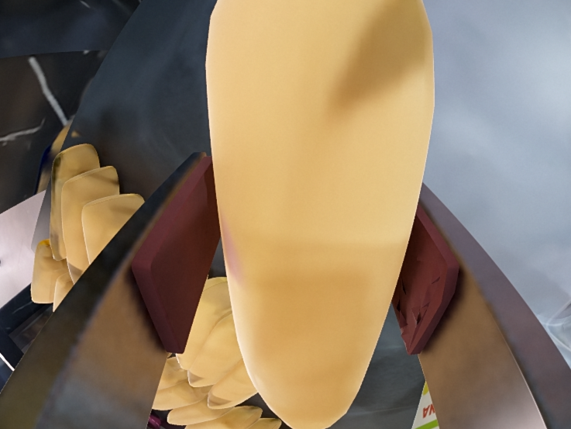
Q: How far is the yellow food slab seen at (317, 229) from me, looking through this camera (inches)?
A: Depth: 1.7 inches.
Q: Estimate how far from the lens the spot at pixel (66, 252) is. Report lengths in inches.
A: Estimated at 8.8 inches.
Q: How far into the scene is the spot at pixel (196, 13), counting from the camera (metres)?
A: I'd say 0.161 metres.
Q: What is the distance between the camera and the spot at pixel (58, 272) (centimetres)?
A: About 27.0 centimetres.
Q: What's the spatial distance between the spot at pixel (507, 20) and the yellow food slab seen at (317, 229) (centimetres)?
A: Around 18.4 centimetres, point to point.
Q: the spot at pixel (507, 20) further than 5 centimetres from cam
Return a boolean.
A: true
